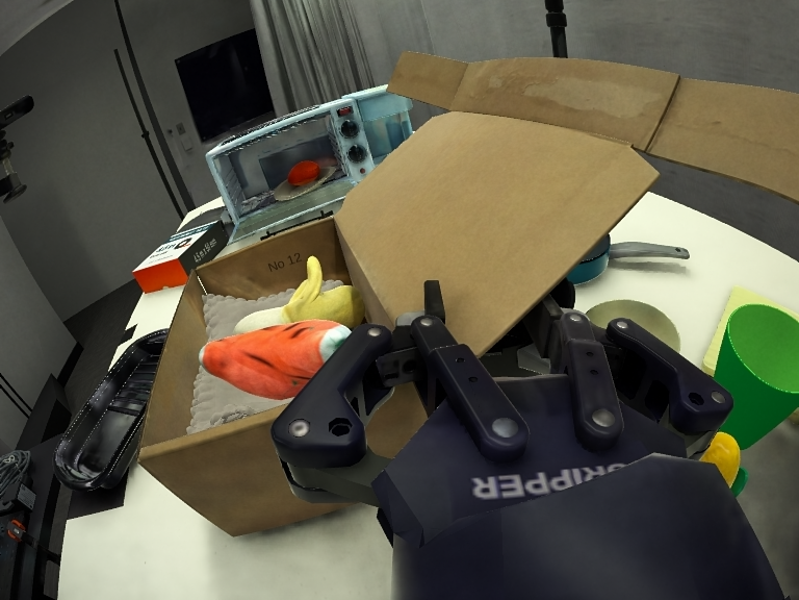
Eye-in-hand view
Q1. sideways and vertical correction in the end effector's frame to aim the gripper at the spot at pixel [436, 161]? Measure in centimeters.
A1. Shift 1.3 cm left and 5.0 cm up.

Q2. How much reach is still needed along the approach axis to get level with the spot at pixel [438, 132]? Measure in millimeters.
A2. About 194 mm along the axis.

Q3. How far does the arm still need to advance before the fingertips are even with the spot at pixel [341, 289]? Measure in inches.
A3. 5.0 in or so.

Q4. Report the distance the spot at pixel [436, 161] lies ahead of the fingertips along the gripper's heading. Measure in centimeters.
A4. Around 14.0 cm to go.

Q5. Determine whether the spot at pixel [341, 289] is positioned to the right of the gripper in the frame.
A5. No

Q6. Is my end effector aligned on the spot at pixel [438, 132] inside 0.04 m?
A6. No

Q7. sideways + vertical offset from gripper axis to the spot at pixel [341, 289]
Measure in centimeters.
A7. Go 9.4 cm left and 5.8 cm down.

